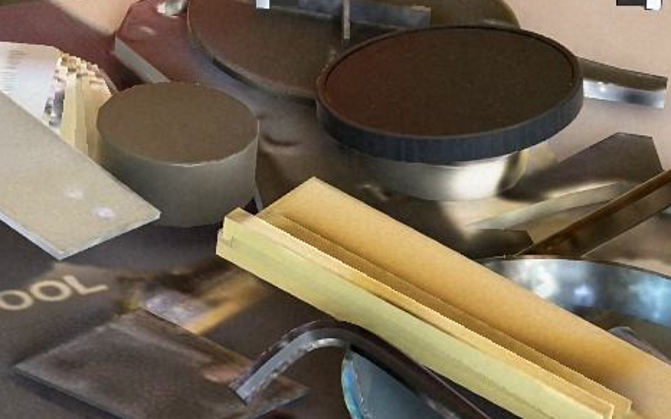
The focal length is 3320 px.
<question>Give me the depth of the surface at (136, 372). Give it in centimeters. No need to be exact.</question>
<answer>approx. 82 centimeters</answer>
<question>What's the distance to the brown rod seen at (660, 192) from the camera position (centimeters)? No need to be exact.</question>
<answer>approx. 90 centimeters</answer>
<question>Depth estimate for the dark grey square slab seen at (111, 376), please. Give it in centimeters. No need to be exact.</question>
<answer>approx. 82 centimeters</answer>
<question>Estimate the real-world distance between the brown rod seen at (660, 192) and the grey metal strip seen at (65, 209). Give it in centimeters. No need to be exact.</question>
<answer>approx. 17 centimeters</answer>
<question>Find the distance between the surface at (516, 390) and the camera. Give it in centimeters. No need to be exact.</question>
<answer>approx. 79 centimeters</answer>
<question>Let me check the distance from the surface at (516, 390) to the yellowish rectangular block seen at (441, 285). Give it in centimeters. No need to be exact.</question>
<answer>approx. 5 centimeters</answer>
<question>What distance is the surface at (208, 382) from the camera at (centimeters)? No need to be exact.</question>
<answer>approx. 82 centimeters</answer>
